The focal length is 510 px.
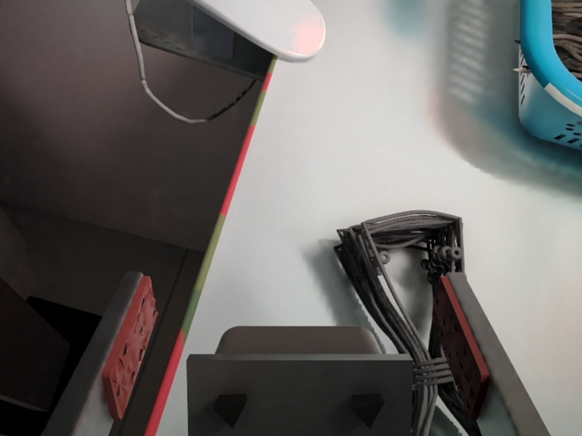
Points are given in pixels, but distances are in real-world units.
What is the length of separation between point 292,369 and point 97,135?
722 millimetres

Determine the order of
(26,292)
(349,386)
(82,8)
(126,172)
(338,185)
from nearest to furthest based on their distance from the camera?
(349,386) < (338,185) < (82,8) < (126,172) < (26,292)

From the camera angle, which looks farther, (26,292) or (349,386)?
(26,292)

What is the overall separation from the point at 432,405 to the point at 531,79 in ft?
0.588

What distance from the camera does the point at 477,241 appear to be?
0.258 m

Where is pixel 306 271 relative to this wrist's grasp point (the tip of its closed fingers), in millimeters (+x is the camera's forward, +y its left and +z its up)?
(76, -6, 0)

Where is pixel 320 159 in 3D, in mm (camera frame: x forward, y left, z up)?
(262, -16, 30)

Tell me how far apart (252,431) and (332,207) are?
0.195 meters

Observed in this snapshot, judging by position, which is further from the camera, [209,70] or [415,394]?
[209,70]

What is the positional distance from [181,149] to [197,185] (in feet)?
0.301

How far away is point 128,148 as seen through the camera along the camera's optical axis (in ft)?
2.390

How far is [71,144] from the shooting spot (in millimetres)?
750

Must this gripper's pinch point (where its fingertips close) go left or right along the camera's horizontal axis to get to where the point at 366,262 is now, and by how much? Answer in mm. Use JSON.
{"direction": "right", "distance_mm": 30}

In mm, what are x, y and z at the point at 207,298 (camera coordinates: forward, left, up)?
(222, 37, -35)

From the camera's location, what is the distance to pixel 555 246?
26.5 centimetres

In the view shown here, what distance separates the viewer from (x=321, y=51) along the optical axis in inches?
11.56

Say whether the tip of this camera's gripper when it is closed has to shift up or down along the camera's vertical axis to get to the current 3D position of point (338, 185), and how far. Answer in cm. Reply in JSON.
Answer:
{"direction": "up", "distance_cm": 4.1}

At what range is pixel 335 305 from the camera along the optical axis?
9.08 inches

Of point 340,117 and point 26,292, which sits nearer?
point 340,117

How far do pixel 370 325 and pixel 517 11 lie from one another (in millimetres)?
246

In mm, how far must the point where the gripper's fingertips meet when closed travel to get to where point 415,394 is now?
78

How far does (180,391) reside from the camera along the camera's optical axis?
0.204 m

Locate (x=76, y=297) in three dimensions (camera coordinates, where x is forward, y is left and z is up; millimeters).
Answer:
(930, 395, -146)

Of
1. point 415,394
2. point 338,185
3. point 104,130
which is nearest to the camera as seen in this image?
point 415,394

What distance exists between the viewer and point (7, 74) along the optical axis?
0.633 m

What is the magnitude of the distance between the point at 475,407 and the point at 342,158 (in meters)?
0.161

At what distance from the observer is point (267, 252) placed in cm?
23.6
